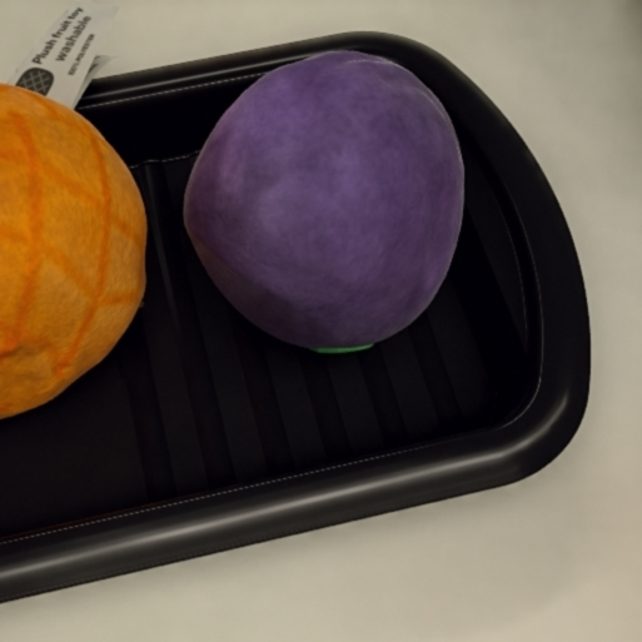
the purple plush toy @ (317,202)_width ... 69 mm.
